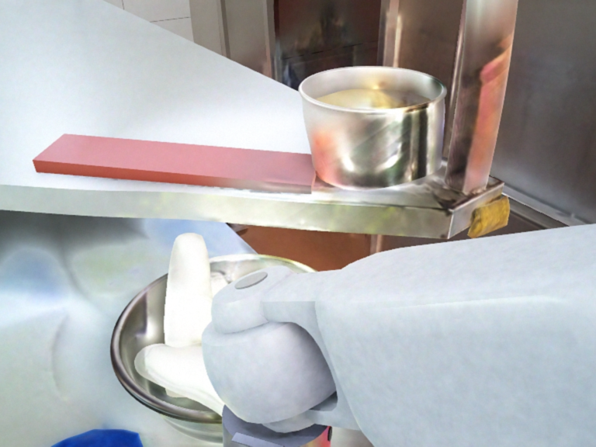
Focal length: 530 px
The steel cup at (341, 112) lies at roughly 17 in from the camera.
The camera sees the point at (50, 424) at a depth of 27 in.
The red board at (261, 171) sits 19 in from the camera.
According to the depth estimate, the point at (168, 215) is 19 in from the camera.
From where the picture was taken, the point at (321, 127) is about 18 in away.
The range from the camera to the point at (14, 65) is 32 in.
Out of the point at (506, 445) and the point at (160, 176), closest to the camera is the point at (506, 445).
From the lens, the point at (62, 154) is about 20 in away.
